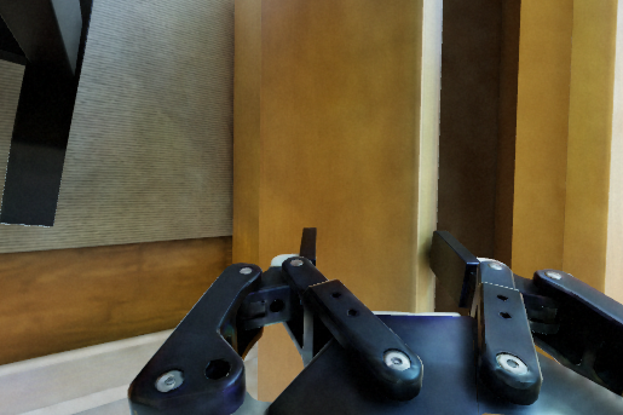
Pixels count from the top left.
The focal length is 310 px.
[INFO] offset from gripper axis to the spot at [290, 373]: 53 mm to the left / 149 mm down.
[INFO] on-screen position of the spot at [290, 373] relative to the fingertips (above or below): Below.
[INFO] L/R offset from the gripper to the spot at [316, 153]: 31 mm to the left.
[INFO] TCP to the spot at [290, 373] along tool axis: 60 mm.
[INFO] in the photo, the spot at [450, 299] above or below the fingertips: Below.
